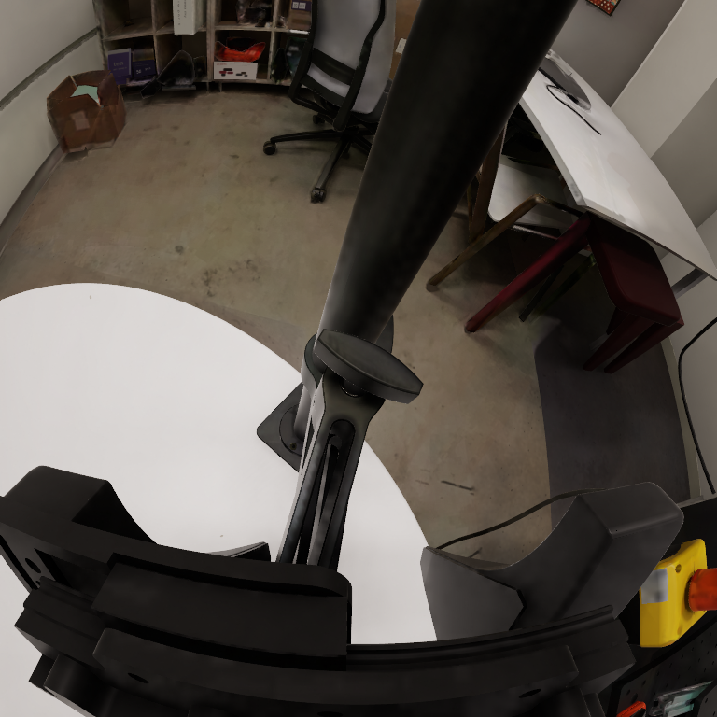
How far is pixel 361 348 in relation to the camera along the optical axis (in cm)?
11.9

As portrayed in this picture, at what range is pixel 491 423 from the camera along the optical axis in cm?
120.6

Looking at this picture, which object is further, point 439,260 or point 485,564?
point 439,260

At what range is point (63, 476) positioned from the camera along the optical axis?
0.150 ft

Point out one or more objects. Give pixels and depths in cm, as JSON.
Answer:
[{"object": "desk chair", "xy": [358, 52], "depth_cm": 100.0}, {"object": "black metal stand", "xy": [354, 371], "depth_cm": 11.6}]

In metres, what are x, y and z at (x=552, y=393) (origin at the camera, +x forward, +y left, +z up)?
(1.316, -0.768, -0.139)

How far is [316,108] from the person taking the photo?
4.310 ft

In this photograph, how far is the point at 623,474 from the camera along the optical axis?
4.079ft

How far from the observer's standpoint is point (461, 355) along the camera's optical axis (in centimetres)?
128.9

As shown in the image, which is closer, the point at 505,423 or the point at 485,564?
the point at 485,564

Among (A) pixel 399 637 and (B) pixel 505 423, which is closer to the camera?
(A) pixel 399 637

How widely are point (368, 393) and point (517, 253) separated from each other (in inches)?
67.88

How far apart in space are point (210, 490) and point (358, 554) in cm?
15.8

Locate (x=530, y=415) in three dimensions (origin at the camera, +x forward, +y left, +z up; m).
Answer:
(1.253, -0.639, -0.213)

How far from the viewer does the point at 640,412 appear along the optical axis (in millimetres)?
1403

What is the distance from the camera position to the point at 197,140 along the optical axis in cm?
148.9

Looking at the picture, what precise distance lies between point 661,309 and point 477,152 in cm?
111.6

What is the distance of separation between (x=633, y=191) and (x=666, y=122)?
68.8 cm
